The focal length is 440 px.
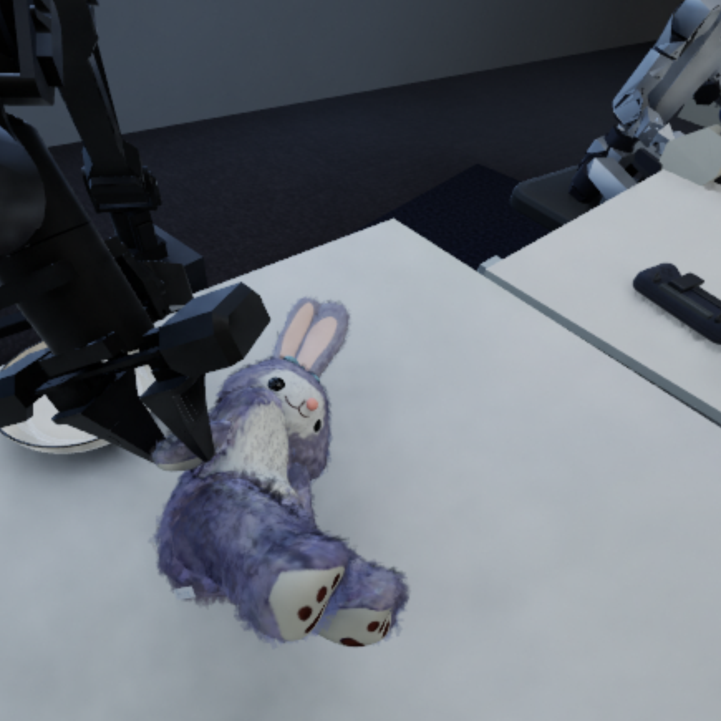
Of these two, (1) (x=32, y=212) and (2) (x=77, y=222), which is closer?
(1) (x=32, y=212)

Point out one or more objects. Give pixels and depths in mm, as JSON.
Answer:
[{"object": "purple rabbit doll", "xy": [232, 508], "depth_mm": 240}]

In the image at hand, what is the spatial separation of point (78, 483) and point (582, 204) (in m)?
1.550

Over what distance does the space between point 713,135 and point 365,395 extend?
112.7 centimetres

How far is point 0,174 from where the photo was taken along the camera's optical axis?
0.505 ft

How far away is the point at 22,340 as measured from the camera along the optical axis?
1.533 metres

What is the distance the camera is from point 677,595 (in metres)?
0.436

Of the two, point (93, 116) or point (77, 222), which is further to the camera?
point (93, 116)

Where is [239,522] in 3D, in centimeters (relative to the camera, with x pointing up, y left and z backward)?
(-9.4, 6.8, -22.7)

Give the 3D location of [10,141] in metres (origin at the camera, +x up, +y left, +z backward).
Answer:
(0.081, 0.139, -0.179)

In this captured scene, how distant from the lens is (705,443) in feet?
1.959

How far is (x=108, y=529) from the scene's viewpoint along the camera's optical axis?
1.301ft

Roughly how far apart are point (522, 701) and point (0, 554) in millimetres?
488

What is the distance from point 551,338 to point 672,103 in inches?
40.05

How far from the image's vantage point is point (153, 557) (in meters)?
0.384

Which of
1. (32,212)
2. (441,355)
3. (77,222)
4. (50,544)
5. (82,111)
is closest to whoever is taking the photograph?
(32,212)

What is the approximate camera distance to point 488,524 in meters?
0.463

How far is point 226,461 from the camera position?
0.303 m
